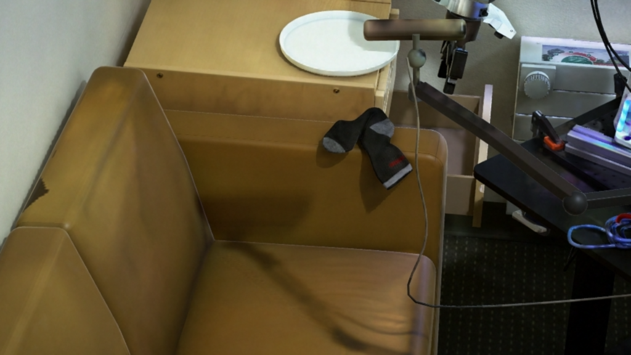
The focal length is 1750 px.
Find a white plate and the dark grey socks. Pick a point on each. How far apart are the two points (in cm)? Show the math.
White plate: pixel (347, 50), depth ≈ 380.1 cm
Dark grey socks: pixel (381, 126), depth ≈ 358.9 cm
Offset in the image plane ≈ 18.3 cm
Depth offset = 380.1 − 358.9 = 21.2 cm
Total distance = √(offset in the image plane² + depth offset²) = √(18.3² + 21.2²) = 28.0 cm
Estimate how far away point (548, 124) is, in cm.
350.7
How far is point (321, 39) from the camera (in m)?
3.838
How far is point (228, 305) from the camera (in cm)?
351.8
